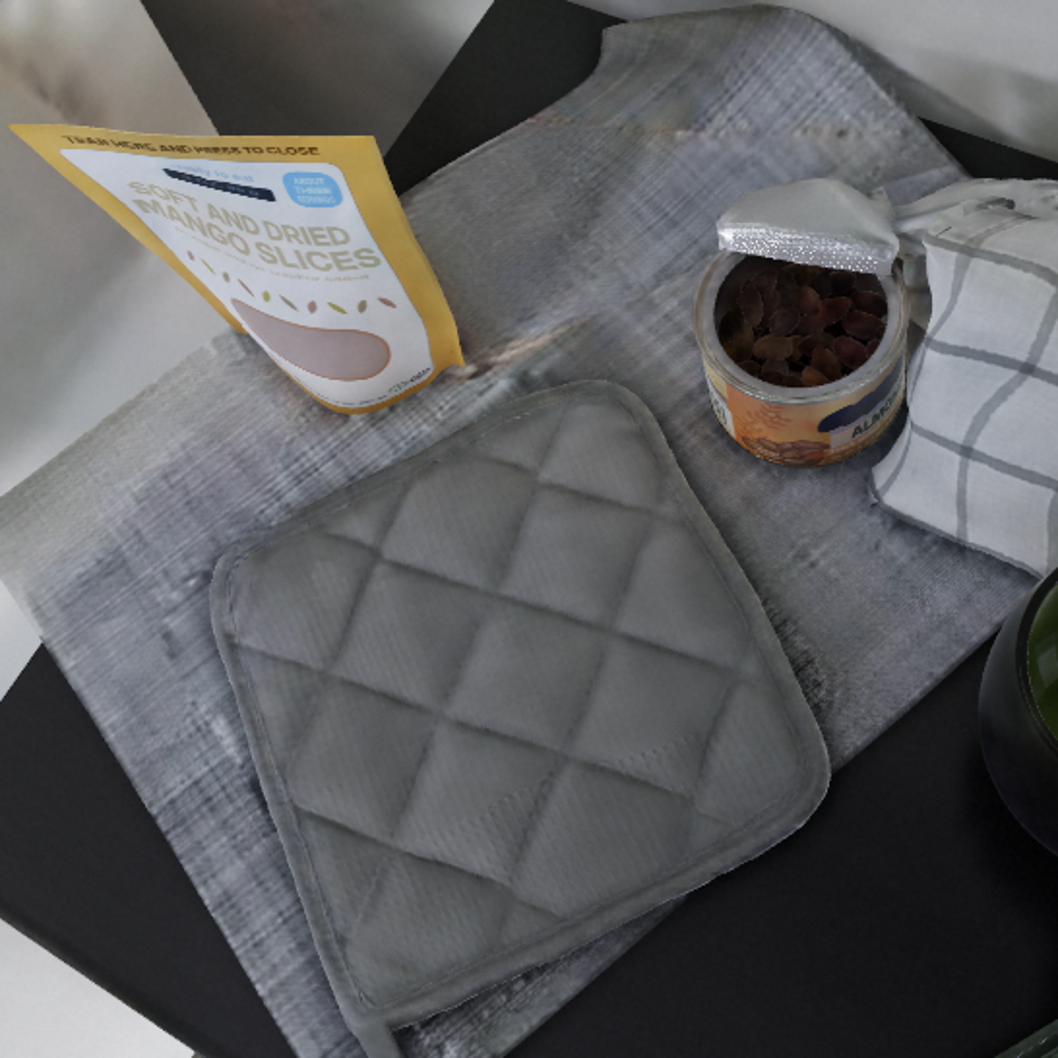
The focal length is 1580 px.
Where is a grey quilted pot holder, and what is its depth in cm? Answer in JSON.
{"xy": [555, 630], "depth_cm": 63.4}
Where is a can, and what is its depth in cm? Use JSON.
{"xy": [791, 221], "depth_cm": 63.2}
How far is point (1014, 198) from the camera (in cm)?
65.1
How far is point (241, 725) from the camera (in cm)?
64.9
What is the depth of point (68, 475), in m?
0.72
